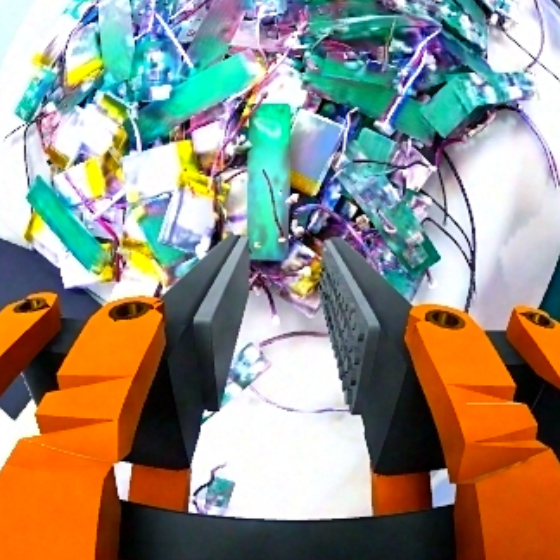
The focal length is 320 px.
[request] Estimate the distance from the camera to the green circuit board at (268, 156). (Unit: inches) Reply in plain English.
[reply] About 5.0in from the camera.
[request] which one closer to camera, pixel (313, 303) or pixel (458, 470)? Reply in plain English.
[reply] Pixel (458, 470) is closest.
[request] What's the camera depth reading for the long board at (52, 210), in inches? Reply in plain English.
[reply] Its depth is about 5.4in.
